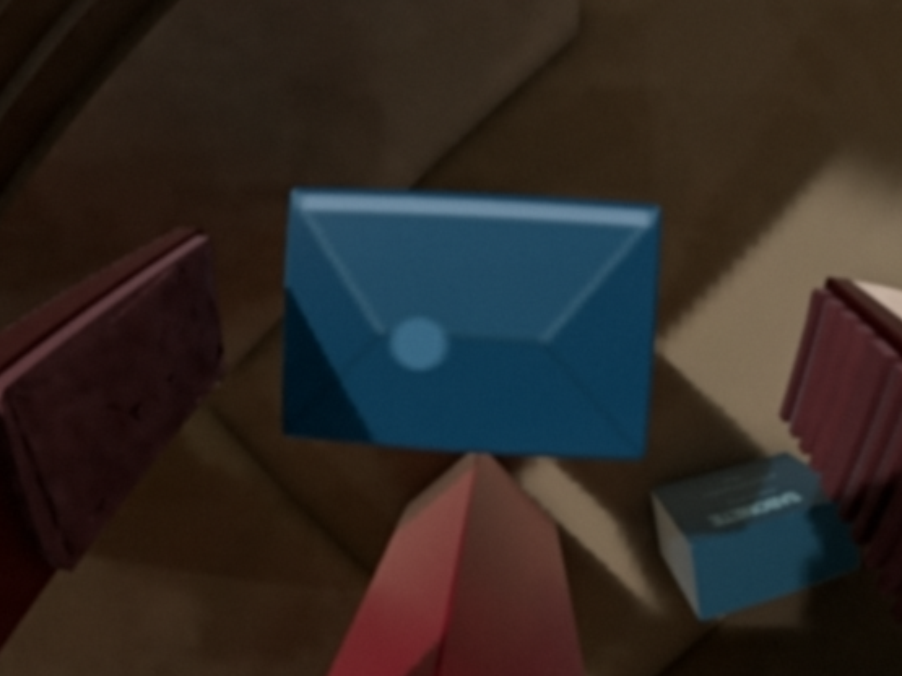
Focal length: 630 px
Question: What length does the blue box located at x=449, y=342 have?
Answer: roughly 2.2 inches

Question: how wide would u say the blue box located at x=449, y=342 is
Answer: roughly 1.5 inches

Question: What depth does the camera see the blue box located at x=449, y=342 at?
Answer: roughly 3.6 inches

